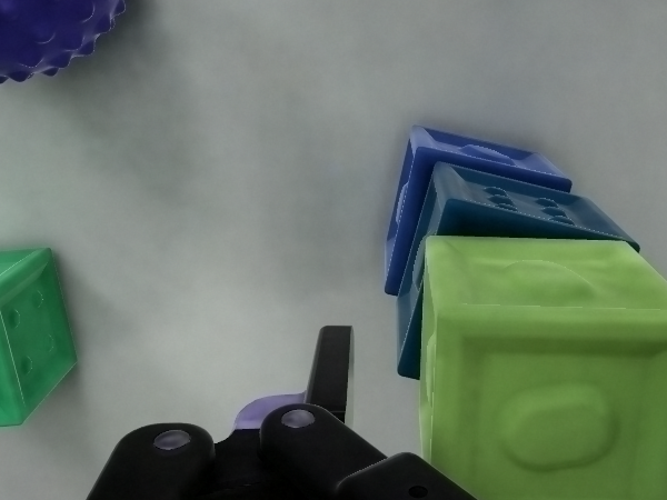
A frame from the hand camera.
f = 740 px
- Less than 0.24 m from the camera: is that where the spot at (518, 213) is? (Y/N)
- Y
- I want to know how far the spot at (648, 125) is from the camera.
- 285 mm
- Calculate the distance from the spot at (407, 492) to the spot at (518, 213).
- 117 mm
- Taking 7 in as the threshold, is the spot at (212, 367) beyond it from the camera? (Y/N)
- Y
